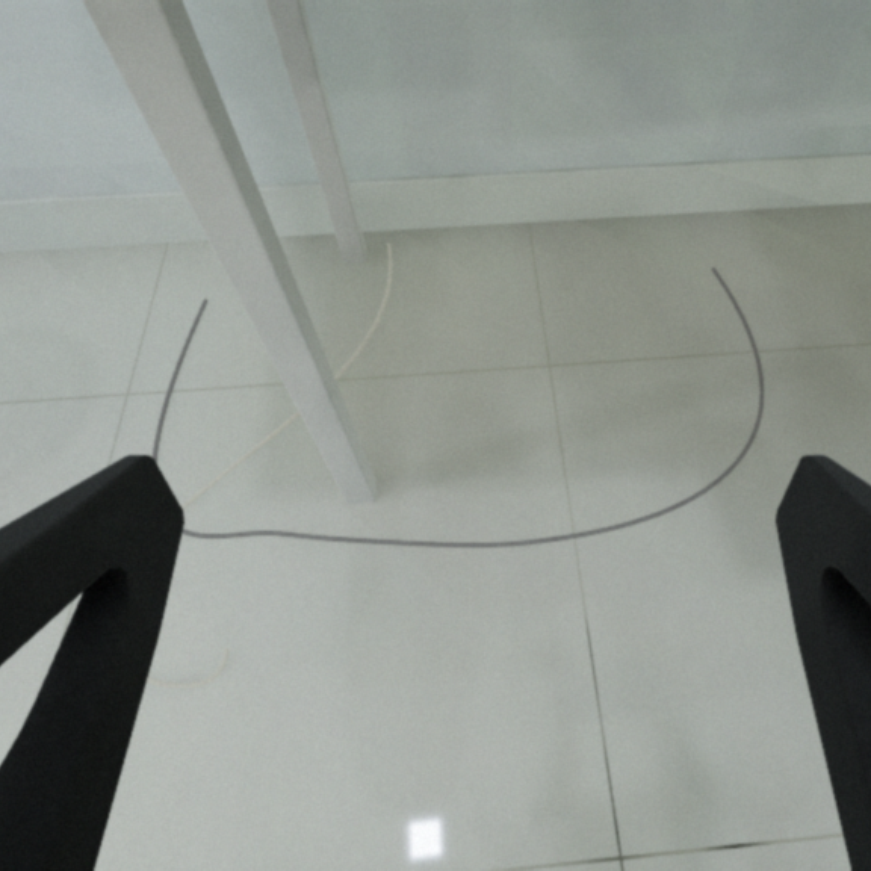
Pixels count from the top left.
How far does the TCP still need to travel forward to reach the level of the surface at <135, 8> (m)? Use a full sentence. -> The approach depth from the fingertips to the surface at <135, 8> is about 0.307m.
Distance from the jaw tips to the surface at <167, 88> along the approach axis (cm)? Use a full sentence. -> Counting only the direction the gripper points, the surface at <167, 88> is ahead of the jaw tips by 31.7cm.
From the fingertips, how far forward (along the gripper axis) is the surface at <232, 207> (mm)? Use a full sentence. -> The along-axis distance from the fingertips to the surface at <232, 207> works out to 339mm.
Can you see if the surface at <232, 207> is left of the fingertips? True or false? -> True
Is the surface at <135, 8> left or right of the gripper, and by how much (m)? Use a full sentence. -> For the fingers to line up with the surface at <135, 8>, the hand should shift 0.179m to the left.
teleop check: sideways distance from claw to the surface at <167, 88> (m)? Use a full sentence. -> Laterally, the surface at <167, 88> lies away from the gripper tips by 0.182m to the left.
